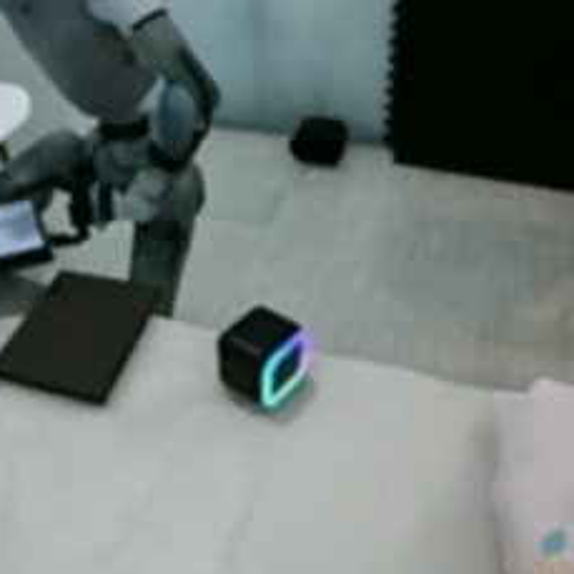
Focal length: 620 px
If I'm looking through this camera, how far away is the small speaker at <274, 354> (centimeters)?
63.2 cm
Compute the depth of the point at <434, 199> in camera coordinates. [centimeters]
185.4 cm
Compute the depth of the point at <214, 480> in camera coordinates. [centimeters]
59.6 cm
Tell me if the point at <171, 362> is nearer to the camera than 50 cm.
no
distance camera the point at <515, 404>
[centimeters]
59.8 cm
